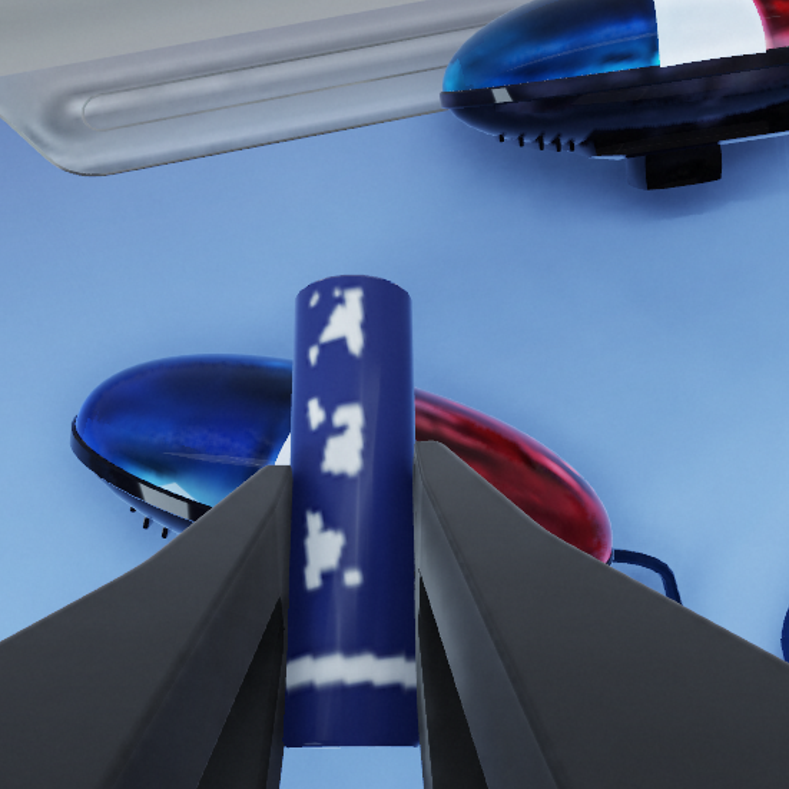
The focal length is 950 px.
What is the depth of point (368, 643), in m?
0.091
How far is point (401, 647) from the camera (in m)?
0.093
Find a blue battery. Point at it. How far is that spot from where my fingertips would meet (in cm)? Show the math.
Where the fingertips would meet: pixel (353, 503), depth ~ 10.4 cm
Blue battery: pixel (351, 510), depth ~ 9.6 cm
Ahead = object depth - fingertip depth = 9.6 - 10.4 = -0.8 cm
Right of the fingertips ~ 0.0 cm
Down from the fingertips ~ -0.1 cm
Total distance = sqrt(ahead**2 + right**2 + down**2) = sqrt((-0.8)**2 + 0.0**2 + (-0.1)**2) = 0.8 cm
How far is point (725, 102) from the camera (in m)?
0.212
